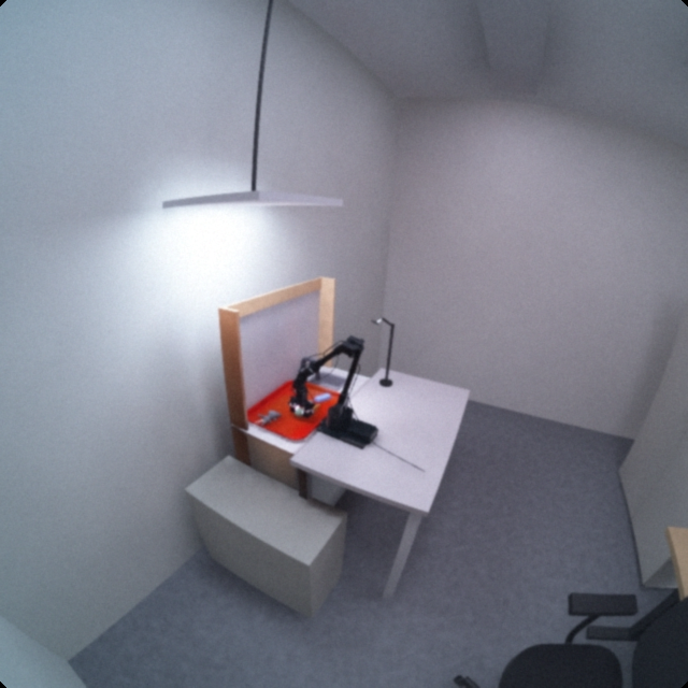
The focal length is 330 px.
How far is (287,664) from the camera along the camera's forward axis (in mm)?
893

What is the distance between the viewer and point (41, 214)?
0.56 metres

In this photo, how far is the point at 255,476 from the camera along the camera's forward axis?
1.29m

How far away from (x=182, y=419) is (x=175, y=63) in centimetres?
134.6

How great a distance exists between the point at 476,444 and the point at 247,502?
1874 millimetres

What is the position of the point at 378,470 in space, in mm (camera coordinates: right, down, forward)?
(122, 442, 1101)

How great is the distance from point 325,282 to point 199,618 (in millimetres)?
1780

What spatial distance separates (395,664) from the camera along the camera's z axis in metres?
0.91

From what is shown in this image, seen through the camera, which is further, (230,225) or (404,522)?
(404,522)

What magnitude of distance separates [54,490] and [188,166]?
46.80 inches

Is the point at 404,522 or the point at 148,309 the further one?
the point at 404,522

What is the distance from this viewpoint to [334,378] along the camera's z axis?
1.77 meters

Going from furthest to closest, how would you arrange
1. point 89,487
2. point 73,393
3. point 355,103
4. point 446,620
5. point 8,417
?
point 355,103 > point 446,620 > point 89,487 > point 73,393 > point 8,417

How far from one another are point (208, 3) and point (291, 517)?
6.531ft

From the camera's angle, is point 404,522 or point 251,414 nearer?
point 251,414

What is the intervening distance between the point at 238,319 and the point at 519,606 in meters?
1.84

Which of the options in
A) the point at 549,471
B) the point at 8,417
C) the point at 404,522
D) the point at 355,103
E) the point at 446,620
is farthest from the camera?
the point at 549,471

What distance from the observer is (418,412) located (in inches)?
57.39

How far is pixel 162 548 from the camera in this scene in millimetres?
1164

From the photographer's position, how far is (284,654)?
3.086 feet

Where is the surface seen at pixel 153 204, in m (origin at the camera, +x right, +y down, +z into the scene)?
(-0.619, -0.452, 0.889)

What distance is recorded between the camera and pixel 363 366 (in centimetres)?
298.9

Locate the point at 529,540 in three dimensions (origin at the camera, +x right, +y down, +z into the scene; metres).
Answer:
(1.085, 1.147, 1.493)
